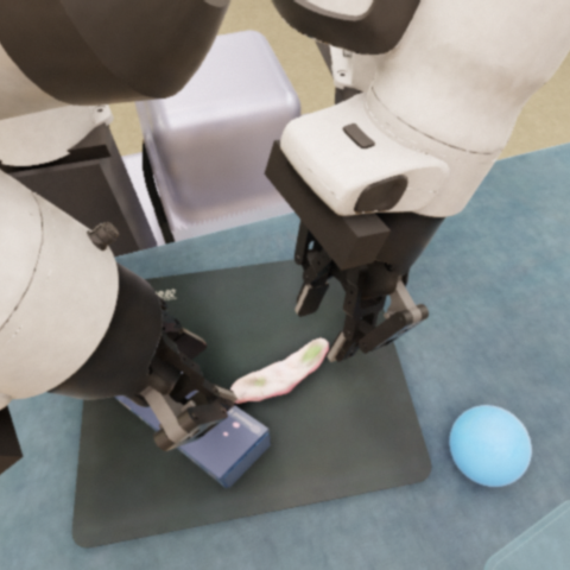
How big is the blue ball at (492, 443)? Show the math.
Actual span ≈ 6.1 cm
Opposite edges: (463, 473), (517, 418)
Span in pixels = √((517 − 463)² + (473 − 418)²) = 77 px
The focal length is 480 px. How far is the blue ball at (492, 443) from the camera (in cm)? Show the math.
Distance = focal length × actual span ÷ span in pixels = 480 × 6.1 ÷ 77 = 38.0 cm
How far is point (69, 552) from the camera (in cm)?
36.9
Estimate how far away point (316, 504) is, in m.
0.391
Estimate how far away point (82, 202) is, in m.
0.655
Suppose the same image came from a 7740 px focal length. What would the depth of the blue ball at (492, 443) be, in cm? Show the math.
Distance = focal length × actual span ÷ span in pixels = 7740 × 6.1 ÷ 77 = 613.2 cm
